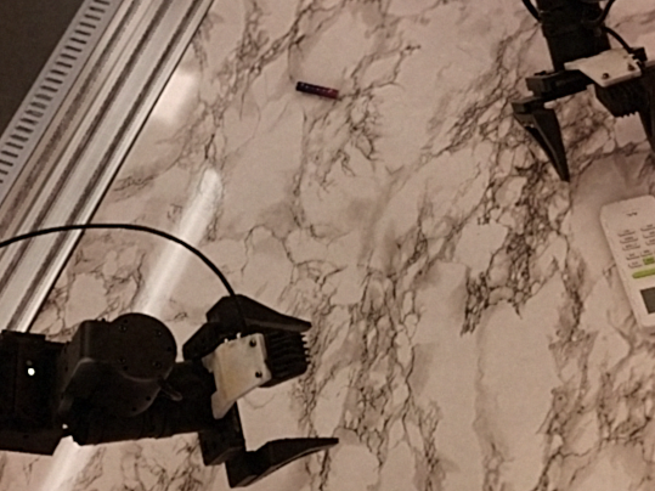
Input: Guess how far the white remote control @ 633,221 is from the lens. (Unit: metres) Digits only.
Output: 1.7
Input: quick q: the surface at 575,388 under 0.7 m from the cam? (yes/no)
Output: No.
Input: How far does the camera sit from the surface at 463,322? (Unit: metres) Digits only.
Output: 1.7
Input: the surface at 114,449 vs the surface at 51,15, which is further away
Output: surface at 51,15
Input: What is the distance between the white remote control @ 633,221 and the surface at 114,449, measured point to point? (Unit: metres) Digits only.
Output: 0.5
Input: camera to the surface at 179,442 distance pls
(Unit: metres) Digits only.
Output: 1.6
